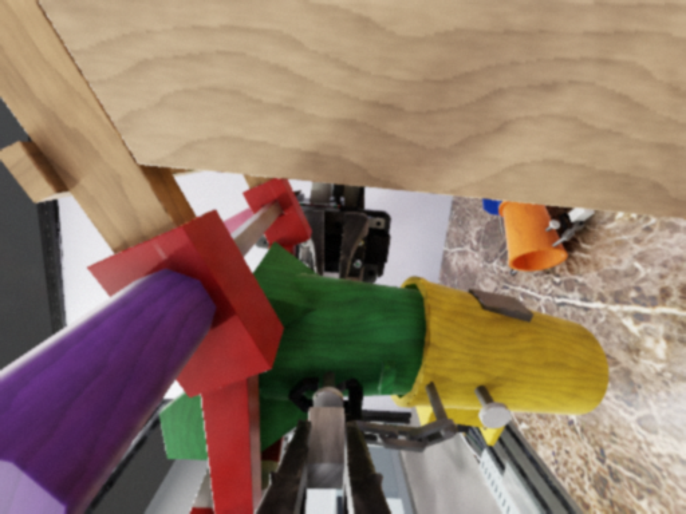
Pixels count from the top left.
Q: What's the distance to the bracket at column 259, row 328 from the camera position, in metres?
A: Approx. 0.072 m.
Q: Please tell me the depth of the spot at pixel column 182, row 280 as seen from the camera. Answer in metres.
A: Approx. 0.059 m.
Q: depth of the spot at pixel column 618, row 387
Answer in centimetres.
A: Approx. 27.7 cm.
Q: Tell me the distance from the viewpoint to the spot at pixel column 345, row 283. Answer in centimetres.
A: Approx. 13.4 cm.
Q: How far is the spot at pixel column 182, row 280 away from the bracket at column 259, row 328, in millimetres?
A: Approx. 22 mm.
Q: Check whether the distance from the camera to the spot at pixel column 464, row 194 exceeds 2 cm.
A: Yes.
